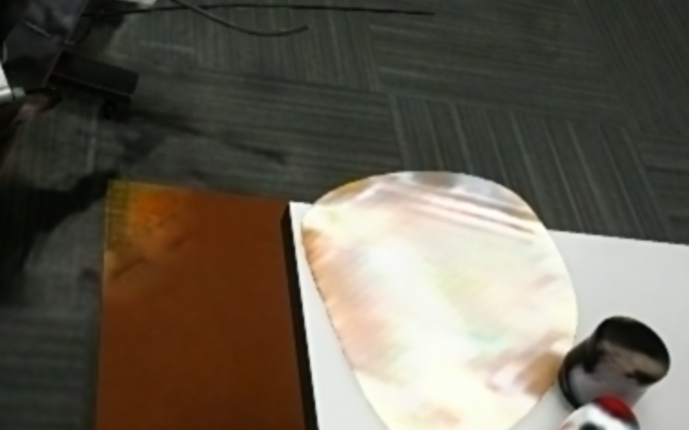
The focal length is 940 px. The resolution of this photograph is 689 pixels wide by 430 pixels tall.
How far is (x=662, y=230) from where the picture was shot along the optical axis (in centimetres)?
206.7

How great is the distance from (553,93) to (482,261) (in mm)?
1439

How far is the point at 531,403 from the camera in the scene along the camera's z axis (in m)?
0.820

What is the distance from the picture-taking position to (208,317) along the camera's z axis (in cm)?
153.5

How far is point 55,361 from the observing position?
1408mm

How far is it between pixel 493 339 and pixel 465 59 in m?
1.474

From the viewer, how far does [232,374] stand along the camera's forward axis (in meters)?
1.485

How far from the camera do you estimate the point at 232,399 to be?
1.457 m

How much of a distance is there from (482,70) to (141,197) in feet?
3.099

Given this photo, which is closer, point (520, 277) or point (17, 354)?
point (520, 277)

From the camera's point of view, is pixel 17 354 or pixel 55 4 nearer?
pixel 55 4

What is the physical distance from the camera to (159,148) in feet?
5.729

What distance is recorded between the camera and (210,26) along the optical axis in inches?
79.30

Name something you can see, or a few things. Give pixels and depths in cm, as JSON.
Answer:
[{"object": "cream rounded sheet", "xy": [443, 356], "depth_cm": 81.5}, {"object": "black cylinder", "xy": [613, 365], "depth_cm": 78.6}]

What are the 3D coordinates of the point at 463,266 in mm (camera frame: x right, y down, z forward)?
(109, 48, 889)

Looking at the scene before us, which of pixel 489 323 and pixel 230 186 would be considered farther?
pixel 230 186

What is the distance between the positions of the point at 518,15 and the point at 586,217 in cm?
65.5

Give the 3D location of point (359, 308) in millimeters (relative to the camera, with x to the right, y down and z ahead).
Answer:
(13, 80, 819)
